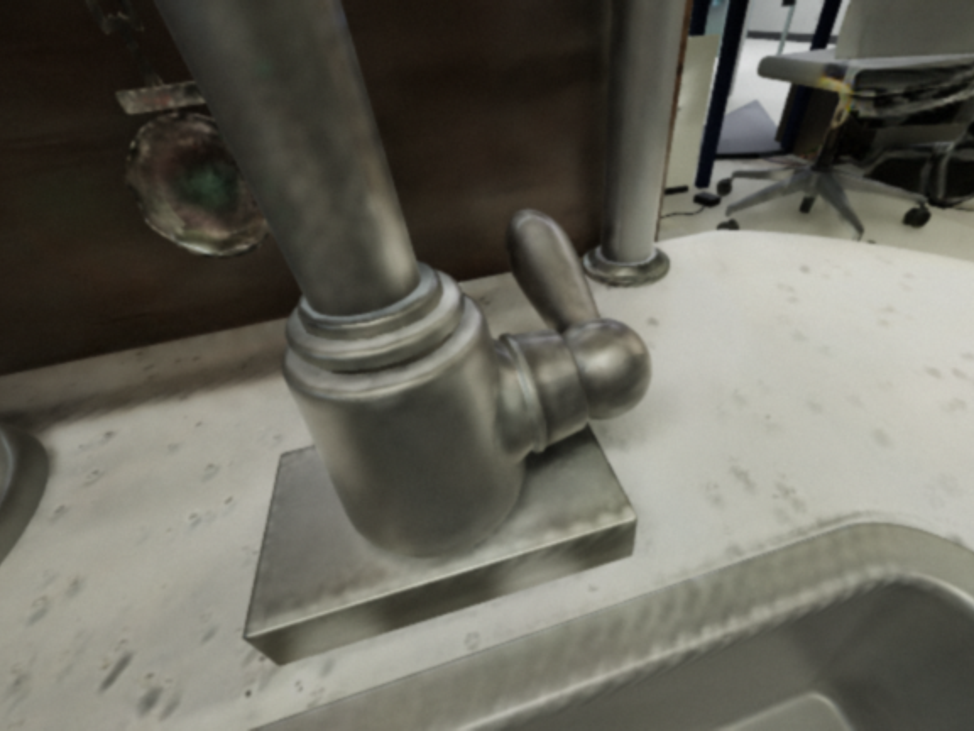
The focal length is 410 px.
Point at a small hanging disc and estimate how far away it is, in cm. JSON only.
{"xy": [202, 200], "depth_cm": 12.3}
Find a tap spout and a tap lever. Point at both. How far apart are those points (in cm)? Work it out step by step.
Tap spout: at (278, 98), depth ~ 4.6 cm
Tap lever: at (575, 374), depth ~ 8.9 cm
Offset across the image ~ 5.0 cm
Depth offset = 8.9 - 4.6 = 4.3 cm
Distance = sqrt(offset across the image**2 + depth offset**2) = sqrt(5.0**2 + 4.3**2) = 6.6 cm
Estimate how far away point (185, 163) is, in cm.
11.9
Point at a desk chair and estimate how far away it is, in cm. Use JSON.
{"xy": [924, 71], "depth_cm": 105.8}
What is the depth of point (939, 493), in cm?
11.5
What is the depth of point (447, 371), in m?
0.067
